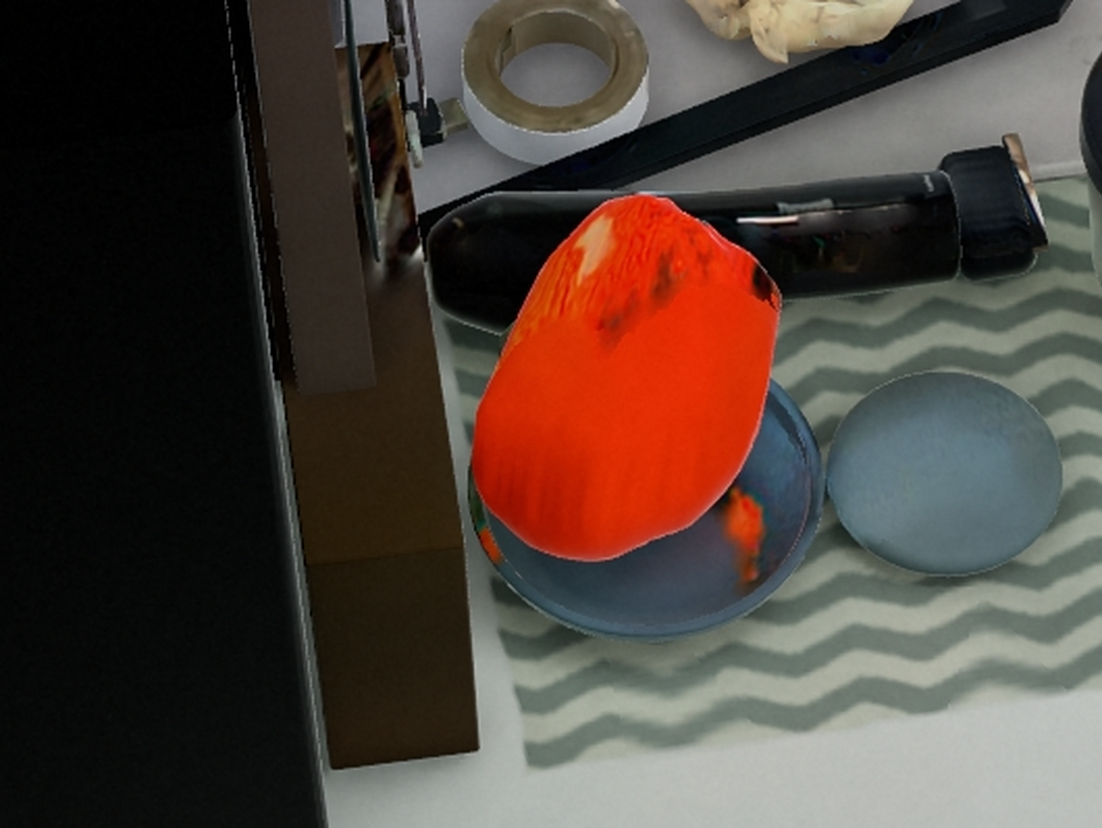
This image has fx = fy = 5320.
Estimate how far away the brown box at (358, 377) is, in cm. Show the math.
True size ≈ 4.2 cm
Edge pixels: (280, 387), (438, 367)
Apparent size = sqrt((438 - 280)^2 + (387 - 367)^2) = 159 px
Distance from the camera = focal length * true size / apparent size = 5320 * 4.2 / 159 = 140.5 cm
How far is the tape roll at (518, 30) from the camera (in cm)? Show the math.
True size ≈ 5.5 cm
Edge pixels: (464, 82), (648, 82)
Apparent size = 648 - 464 = 184 px
Distance from the camera = focal length * true size / apparent size = 5320 * 5.5 / 184 = 159.0 cm
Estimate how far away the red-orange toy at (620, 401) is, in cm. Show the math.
True size ≈ 10.1 cm
Edge pixels: (532, 546), (721, 237)
Apparent size = sqrt((721 - 532)^2 + (546 - 237)^2) = 362 px
Distance from the camera = focal length * true size / apparent size = 5320 * 10.1 / 362 = 148.4 cm
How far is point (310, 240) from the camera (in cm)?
140.5
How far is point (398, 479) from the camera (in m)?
1.398
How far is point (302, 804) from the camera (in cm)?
138.7
